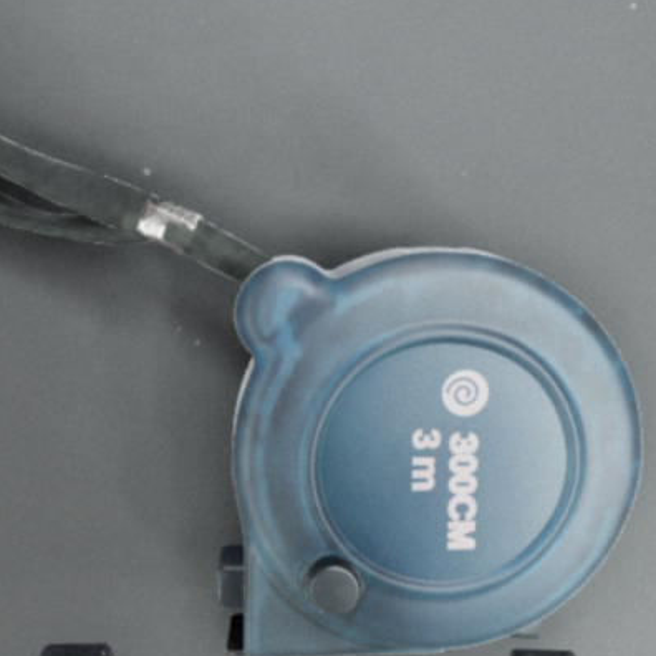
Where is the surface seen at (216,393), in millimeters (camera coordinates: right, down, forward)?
(-19, 11, 155)

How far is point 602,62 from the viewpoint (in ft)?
0.513

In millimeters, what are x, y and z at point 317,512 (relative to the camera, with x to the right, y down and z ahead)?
(-2, 26, 125)

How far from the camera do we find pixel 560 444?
0.126 meters

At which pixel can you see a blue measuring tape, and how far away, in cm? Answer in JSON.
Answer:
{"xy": [463, 424], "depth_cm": 12.5}

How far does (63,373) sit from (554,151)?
0.092 meters

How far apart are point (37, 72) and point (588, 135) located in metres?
0.091

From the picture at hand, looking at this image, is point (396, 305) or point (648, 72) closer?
point (396, 305)

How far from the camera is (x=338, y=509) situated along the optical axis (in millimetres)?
126

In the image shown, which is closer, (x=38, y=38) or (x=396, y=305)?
(x=396, y=305)

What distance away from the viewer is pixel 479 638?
130 mm

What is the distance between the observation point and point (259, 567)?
0.423ft

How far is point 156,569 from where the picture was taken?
15.7 centimetres

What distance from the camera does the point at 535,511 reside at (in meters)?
0.127

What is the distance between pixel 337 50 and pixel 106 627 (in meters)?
0.107

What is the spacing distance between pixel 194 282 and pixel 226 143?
0.023 meters

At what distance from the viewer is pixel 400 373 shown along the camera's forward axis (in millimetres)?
124
